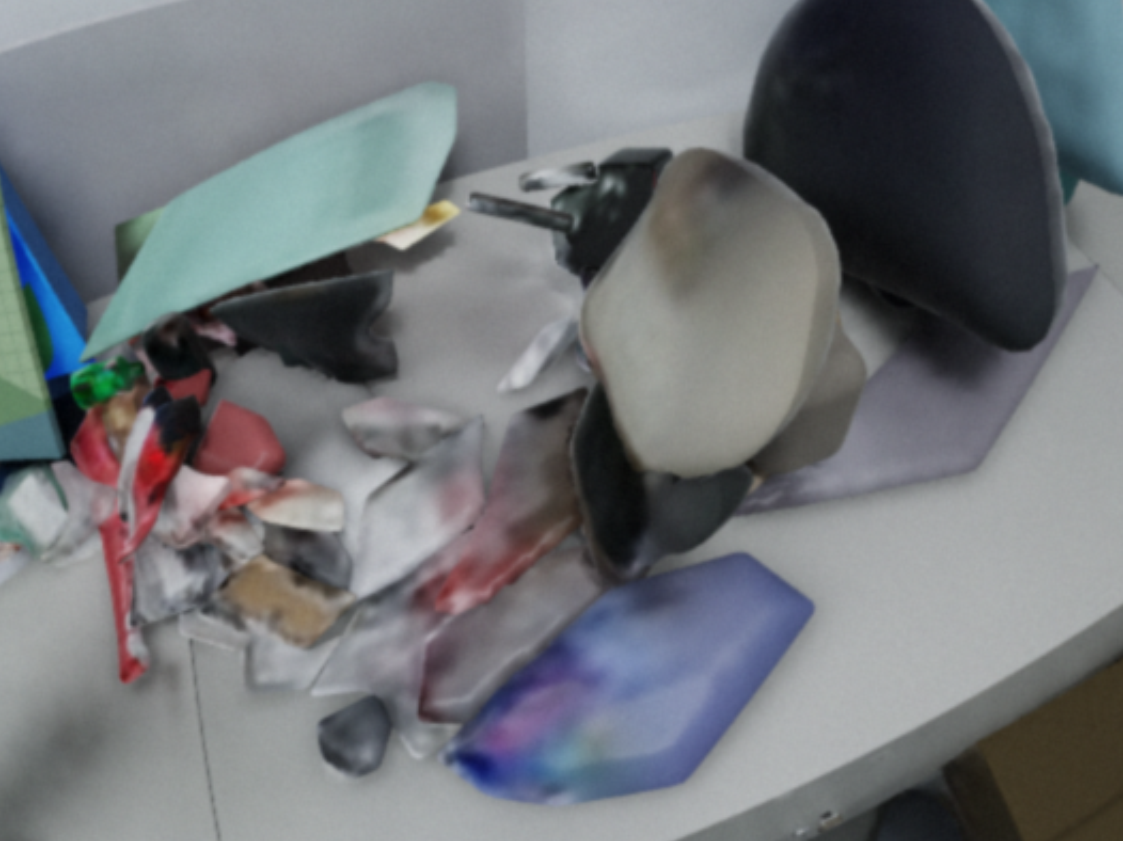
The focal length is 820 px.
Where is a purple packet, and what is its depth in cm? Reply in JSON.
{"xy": [577, 705], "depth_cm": 42.4}
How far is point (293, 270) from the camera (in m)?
0.607
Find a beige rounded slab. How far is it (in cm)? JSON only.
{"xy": [739, 312], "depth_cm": 39.7}
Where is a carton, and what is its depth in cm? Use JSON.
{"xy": [1077, 812], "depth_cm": 78.1}
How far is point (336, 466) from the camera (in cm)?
53.5
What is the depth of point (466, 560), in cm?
48.4
